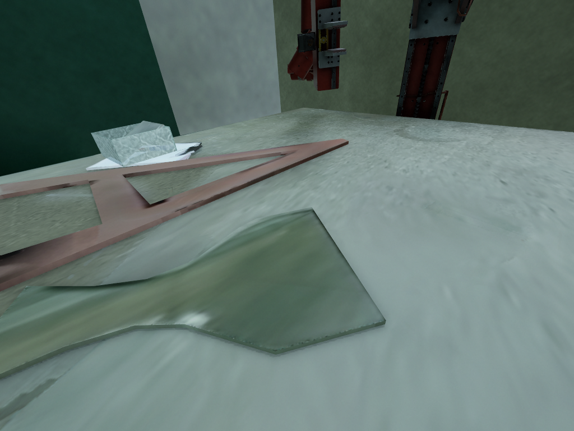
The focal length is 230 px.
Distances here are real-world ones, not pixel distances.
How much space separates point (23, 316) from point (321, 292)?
26.5 cm

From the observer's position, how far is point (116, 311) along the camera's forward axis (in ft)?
0.674

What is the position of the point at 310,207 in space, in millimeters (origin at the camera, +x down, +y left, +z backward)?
(-11, -33, -330)

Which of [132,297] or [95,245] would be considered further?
[95,245]

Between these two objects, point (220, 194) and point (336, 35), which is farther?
point (336, 35)

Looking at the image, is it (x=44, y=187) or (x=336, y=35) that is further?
(x=44, y=187)

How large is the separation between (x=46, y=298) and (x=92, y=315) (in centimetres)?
6.5

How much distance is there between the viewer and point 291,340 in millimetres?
173

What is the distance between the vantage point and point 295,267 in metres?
0.235

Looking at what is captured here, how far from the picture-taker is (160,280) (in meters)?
0.233

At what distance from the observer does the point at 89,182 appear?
460 mm

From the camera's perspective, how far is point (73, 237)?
302 mm

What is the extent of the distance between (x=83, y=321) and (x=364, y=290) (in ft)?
0.795

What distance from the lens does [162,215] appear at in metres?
0.332

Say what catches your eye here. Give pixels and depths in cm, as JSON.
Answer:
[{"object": "clear textured glass box", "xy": [162, 144], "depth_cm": 58.3}]

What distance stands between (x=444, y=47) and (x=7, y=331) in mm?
1188

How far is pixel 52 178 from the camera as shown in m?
0.493

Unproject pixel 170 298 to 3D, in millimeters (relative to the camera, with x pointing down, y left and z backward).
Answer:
(76, 106, -213)
